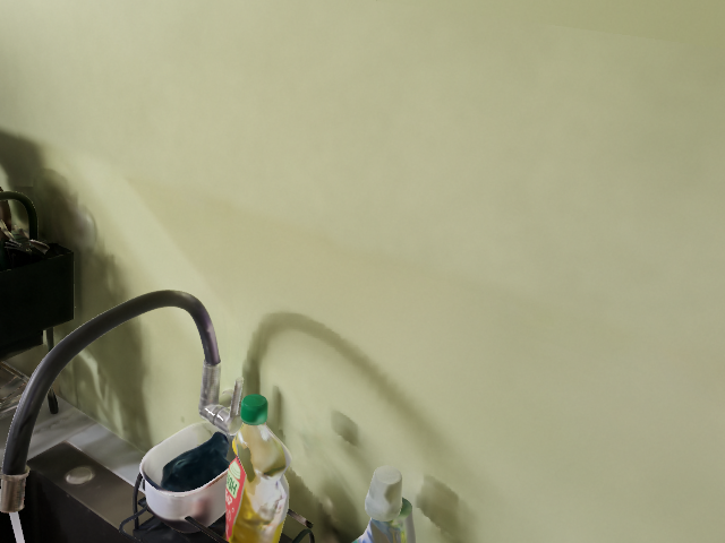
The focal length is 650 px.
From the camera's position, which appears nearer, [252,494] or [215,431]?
[252,494]

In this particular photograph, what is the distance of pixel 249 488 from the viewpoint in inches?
31.39

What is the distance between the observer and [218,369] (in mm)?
865

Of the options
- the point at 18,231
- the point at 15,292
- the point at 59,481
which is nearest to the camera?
the point at 15,292

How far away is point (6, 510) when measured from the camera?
0.616m

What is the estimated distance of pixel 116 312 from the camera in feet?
2.209

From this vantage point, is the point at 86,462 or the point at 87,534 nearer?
the point at 87,534

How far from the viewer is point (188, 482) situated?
0.854 meters

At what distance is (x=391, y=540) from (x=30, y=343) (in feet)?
2.121

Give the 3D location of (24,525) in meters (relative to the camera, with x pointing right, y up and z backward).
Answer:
(-0.542, -0.407, -1.044)

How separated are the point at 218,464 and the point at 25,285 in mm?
398

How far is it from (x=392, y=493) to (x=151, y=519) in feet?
1.368

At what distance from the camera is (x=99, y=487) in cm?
101.7

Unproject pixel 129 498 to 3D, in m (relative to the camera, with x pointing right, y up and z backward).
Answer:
(-0.358, -0.350, -1.003)

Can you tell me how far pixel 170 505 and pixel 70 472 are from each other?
30.5 cm

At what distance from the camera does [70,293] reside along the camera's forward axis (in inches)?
41.22

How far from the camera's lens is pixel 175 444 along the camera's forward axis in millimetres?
905
